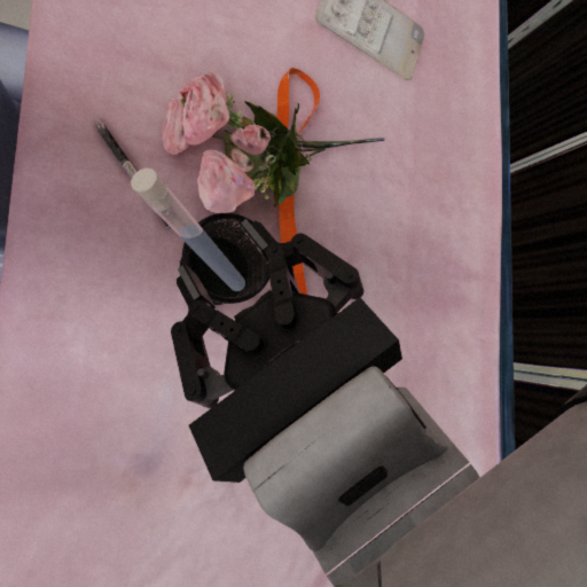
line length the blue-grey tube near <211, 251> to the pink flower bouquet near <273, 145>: 17.3cm
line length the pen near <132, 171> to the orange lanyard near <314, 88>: 27.5cm
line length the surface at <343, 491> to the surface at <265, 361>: 10.5cm
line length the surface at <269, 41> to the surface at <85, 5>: 22.3cm
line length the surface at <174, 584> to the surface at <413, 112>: 70.1cm
